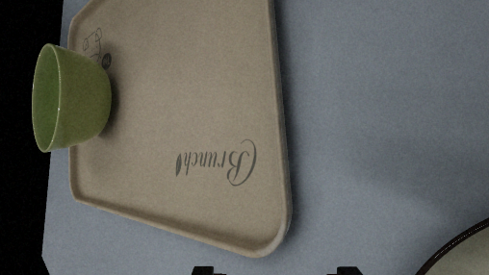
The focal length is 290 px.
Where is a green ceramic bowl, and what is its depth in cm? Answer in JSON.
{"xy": [67, 84], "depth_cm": 28.6}
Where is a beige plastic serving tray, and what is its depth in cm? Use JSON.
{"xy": [161, 63], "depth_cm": 27.4}
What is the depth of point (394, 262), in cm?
13.3
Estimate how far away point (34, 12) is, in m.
1.095
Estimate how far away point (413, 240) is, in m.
0.128
